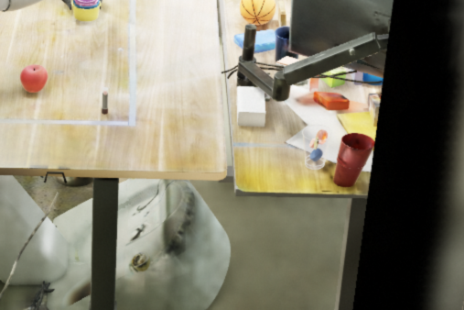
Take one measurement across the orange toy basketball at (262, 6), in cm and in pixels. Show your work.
Actual span ~ 11.6 cm
Endpoints: (239, 6), (276, 6)
Apparent span = 276 - 239 = 37 px
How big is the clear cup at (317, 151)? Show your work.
Actual span ~ 12.3 cm
Endpoints: (317, 124), (317, 169)
Apparent span = 169 - 124 = 45 px
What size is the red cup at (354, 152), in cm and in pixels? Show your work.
Actual span ~ 14.8 cm
Endpoints: (346, 186), (360, 133)
Apparent span = sqrt((360 - 346)**2 + (186 - 133)**2) = 55 px
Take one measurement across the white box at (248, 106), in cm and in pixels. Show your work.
Actual span ~ 8.0 cm
Endpoints: (237, 106), (265, 106)
Apparent span = 265 - 237 = 28 px
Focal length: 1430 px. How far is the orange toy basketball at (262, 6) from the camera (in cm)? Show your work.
Depth = focal length * actual span / apparent span = 1430 * 11.6 / 37 = 448.3 cm
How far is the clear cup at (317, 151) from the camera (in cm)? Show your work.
Depth = focal length * actual span / apparent span = 1430 * 12.3 / 45 = 390.9 cm
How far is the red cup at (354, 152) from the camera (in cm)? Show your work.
Depth = focal length * actual span / apparent span = 1430 * 14.8 / 55 = 384.8 cm
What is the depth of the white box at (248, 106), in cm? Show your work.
Depth = focal length * actual span / apparent span = 1430 * 8.0 / 28 = 408.6 cm
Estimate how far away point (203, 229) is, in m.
4.679
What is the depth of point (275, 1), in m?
4.772
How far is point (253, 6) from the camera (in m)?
4.534
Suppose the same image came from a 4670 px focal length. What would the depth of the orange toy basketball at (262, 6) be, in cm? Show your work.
Depth = focal length * actual span / apparent span = 4670 * 11.6 / 37 = 1464.1 cm
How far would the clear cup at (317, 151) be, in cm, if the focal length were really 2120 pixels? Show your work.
Depth = focal length * actual span / apparent span = 2120 * 12.3 / 45 = 579.5 cm
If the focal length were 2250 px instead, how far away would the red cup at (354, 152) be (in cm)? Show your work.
Depth = focal length * actual span / apparent span = 2250 * 14.8 / 55 = 605.5 cm
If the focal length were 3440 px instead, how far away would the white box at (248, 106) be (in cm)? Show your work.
Depth = focal length * actual span / apparent span = 3440 * 8.0 / 28 = 982.9 cm
